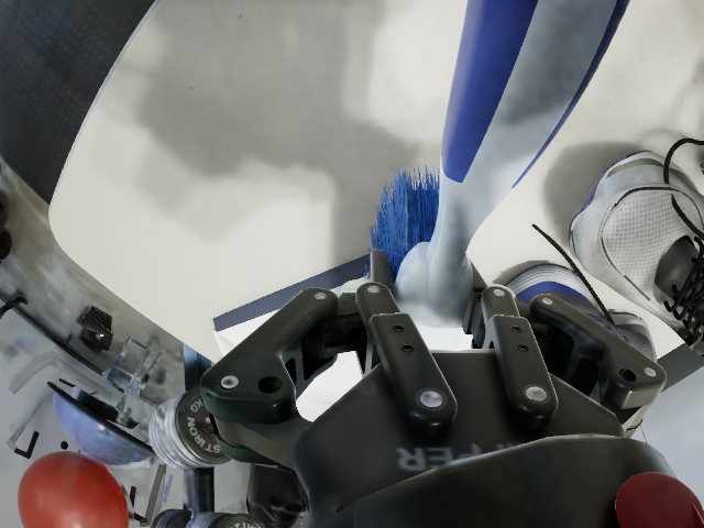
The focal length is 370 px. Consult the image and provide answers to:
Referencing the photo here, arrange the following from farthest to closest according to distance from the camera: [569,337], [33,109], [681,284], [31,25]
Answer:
[33,109], [31,25], [681,284], [569,337]

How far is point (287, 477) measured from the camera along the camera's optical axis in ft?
5.657

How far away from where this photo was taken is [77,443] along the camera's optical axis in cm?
106.1

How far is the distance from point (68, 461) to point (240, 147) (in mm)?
1669

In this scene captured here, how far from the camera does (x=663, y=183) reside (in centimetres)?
16.8

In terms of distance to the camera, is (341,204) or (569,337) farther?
(341,204)

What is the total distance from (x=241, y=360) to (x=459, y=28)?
0.192 metres

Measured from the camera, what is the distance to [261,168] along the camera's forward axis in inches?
8.96

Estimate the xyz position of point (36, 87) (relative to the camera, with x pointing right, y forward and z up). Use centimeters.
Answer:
(-121.3, 91.3, 67.9)

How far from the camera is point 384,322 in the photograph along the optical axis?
0.327 feet

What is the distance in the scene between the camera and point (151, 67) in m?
0.181

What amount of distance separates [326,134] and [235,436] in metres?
0.178

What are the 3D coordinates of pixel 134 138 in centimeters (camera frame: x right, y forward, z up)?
(-15.1, 21.2, 8.7)

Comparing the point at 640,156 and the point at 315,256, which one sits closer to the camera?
the point at 640,156

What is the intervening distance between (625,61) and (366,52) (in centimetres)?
16.5

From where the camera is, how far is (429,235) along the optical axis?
0.453ft

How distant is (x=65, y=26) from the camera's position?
786mm
